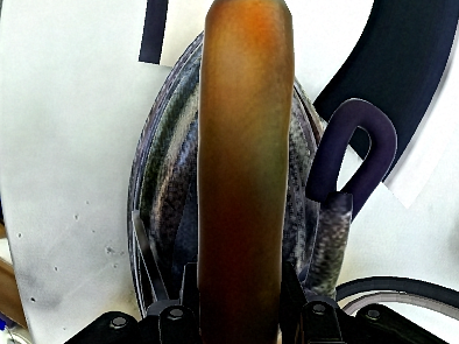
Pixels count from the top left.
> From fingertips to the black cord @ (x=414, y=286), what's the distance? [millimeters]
157 millimetres
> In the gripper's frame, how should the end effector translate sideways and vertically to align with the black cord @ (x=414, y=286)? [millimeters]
right: 141 millimetres / down: 48 millimetres
